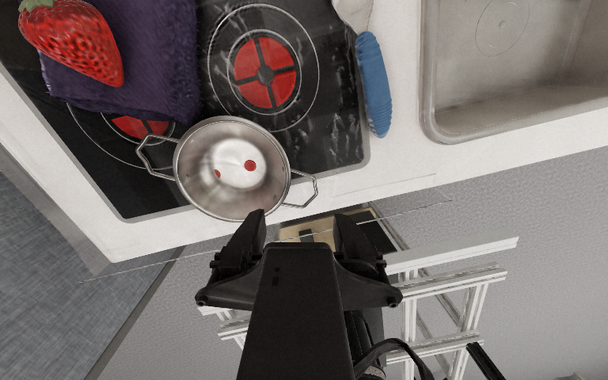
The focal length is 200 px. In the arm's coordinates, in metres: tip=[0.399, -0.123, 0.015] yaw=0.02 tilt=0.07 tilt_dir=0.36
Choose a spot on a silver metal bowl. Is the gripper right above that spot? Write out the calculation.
Silver metal bowl: at (245, 139)
Spot straight below the gripper: (297, 187)
Offset right in the picture: about -0.047 m
Offset up in the picture: about 0.054 m
Picture right, in the arm's axes = (cos(yaw), sin(yaw)) = (cos(0.02), sin(0.02)) = (1.000, 0.020)
Picture up, in the arm's axes = (-sin(yaw), cos(yaw)) = (-0.020, 1.000)
Move = offset right * picture right + offset up * picture up = -0.047 * (1.000, 0.020) + 0.054 * (-0.020, 1.000) = (-0.048, 0.053) m
New position = tip + move = (0.399, -0.123) + (-0.048, 0.053) = (0.351, -0.070) m
Distance to move = sqrt((-0.048)^2 + 0.053^2) = 0.072 m
Lined up (within 0.02 m)? 0.072 >= 0.02, so no
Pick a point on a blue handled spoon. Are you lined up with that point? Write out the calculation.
Blue handled spoon: at (378, 106)
Spot straight below the gripper: (297, 187)
Offset right in the picture: about 0.070 m
Offset up in the picture: about 0.083 m
Picture right, in the arm's axes = (cos(yaw), sin(yaw)) = (cos(0.02), sin(0.02)) = (1.000, 0.020)
Picture up, in the arm's axes = (-sin(yaw), cos(yaw)) = (-0.020, 1.000)
Move = offset right * picture right + offset up * picture up = 0.070 * (1.000, 0.020) + 0.083 * (-0.020, 1.000) = (0.068, 0.084) m
New position = tip + move = (0.399, -0.123) + (0.068, 0.084) = (0.467, -0.039) m
Distance to move = sqrt(0.068^2 + 0.084^2) = 0.108 m
Lined up (within 0.02 m)? 0.108 >= 0.02, so no
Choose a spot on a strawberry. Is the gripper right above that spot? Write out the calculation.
Strawberry: at (69, 33)
Spot straight below the gripper: (297, 187)
Offset right in the picture: about -0.125 m
Offset up in the picture: about 0.122 m
Picture right, in the arm's axes = (cos(yaw), sin(yaw)) = (cos(0.02), sin(0.02)) = (1.000, 0.020)
Picture up, in the arm's axes = (-sin(yaw), cos(yaw)) = (-0.020, 1.000)
Move = offset right * picture right + offset up * picture up = -0.125 * (1.000, 0.020) + 0.122 * (-0.020, 1.000) = (-0.127, 0.119) m
New position = tip + move = (0.399, -0.123) + (-0.127, 0.119) = (0.272, -0.004) m
Distance to move = sqrt((-0.127)^2 + 0.119^2) = 0.174 m
Lined up (within 0.02 m)? 0.174 >= 0.02, so no
